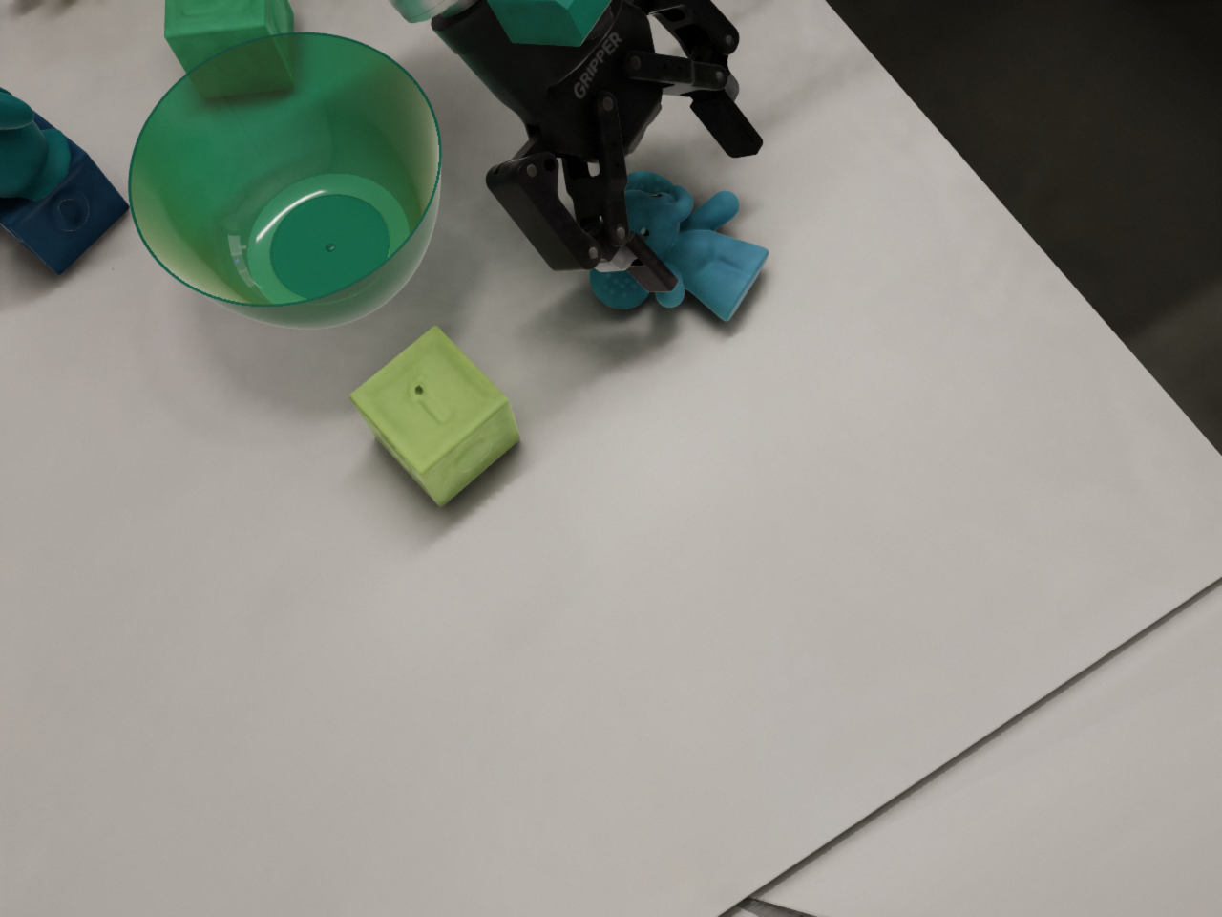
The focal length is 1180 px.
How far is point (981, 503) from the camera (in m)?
0.578
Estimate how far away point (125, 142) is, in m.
0.669
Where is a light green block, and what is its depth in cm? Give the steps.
Pixel: (446, 422)
Endpoints: (391, 360), (485, 468)
Apparent span = √((485 − 391)² + (468 − 360)²) = 143 px
True span ≈ 7.3 cm
Distance = focal length × true span / apparent span = 1180 × 7.3 / 143 = 60.2 cm
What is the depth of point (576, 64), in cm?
50.2
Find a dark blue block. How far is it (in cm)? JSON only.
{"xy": [90, 197], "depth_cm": 62.6}
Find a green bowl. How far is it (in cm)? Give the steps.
Pixel: (339, 131)
Endpoints: (137, 138), (437, 213)
Apparent span = √((437 − 137)² + (213 − 138)²) = 309 px
True span ≈ 15.6 cm
Distance = focal length × true span / apparent span = 1180 × 15.6 / 309 = 59.6 cm
